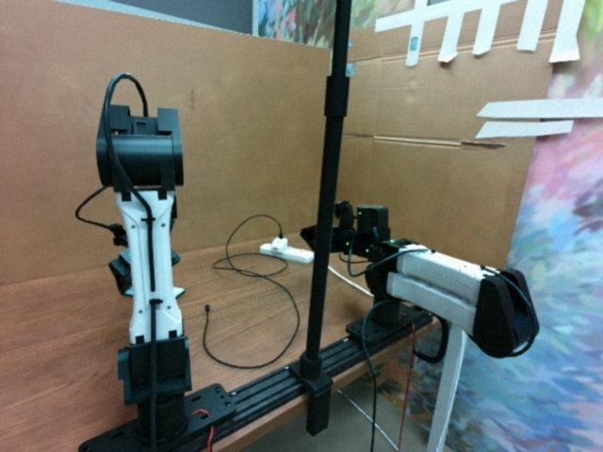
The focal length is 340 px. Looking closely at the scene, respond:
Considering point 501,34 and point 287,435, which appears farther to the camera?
point 287,435

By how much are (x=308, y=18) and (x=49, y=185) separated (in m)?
1.349

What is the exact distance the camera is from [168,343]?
1.438 feet

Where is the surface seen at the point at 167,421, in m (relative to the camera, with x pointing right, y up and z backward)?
(-0.177, -0.258, -0.444)

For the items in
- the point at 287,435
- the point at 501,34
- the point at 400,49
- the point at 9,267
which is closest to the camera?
the point at 9,267

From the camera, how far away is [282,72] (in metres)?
1.333

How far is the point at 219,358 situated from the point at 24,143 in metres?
0.793

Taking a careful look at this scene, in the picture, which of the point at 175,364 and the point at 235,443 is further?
the point at 235,443

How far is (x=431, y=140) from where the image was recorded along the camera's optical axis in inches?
47.95

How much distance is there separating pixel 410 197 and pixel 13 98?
1278mm

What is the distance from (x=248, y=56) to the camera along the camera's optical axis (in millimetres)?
1234

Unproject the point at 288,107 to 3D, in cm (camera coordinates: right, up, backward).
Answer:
(-5.3, 49.0, -139.2)

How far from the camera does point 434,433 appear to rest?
129.6 centimetres

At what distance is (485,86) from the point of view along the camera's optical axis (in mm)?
1056

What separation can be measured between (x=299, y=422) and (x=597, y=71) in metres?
1.561

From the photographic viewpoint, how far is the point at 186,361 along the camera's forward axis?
1.481 ft

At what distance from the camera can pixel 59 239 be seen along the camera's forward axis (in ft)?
3.288
